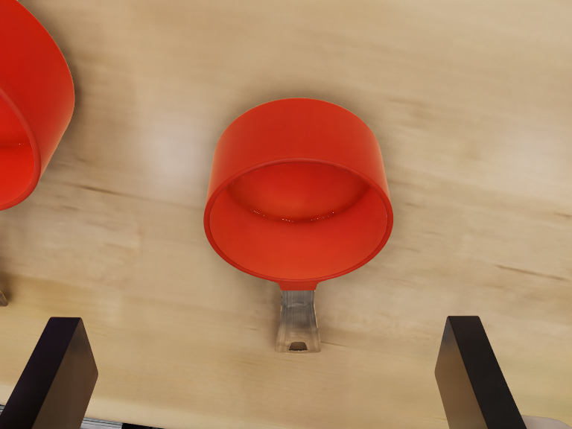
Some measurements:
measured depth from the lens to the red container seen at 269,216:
0.213 meters
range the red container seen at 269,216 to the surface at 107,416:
0.162 meters
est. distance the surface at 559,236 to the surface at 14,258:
0.234 meters
